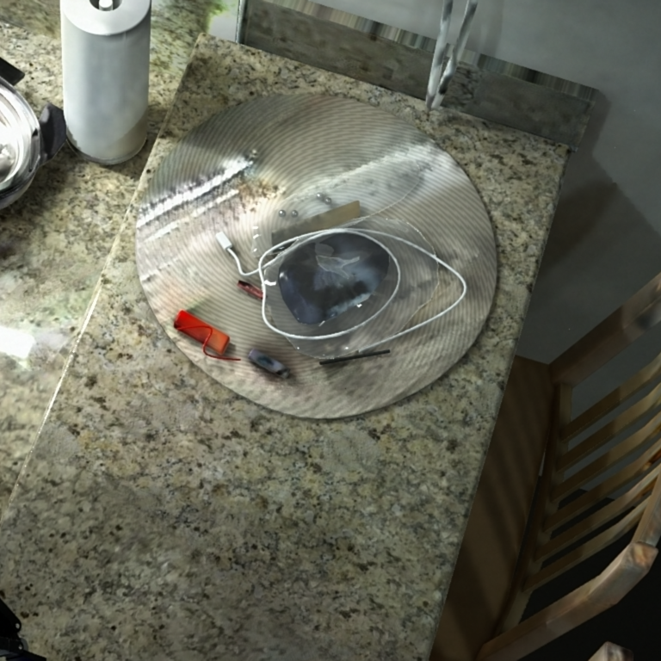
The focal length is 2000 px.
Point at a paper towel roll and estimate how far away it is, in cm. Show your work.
Position in the image: (98, 130)
Endpoints: (63, 79), (148, 79)
Span in the image = 148 - 63 = 85 px
True span ≈ 10.6 cm
Depth = focal length × true span / span in the image = 2000 × 10.6 / 85 = 249.4 cm
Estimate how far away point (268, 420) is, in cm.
233.0
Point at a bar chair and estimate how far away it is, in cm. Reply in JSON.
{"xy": [484, 577], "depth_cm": 262.8}
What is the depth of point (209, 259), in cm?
241.7
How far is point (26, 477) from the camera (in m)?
2.264
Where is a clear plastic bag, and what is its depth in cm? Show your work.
Position in the image: (341, 278)
Endpoints: (272, 316), (435, 253)
Span in the image = √((435 - 272)² + (316 - 253)²) = 175 px
True span ≈ 21.8 cm
Depth = focal length × true span / span in the image = 2000 × 21.8 / 175 = 249.1 cm
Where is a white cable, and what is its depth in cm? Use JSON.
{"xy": [224, 239], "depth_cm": 241.7}
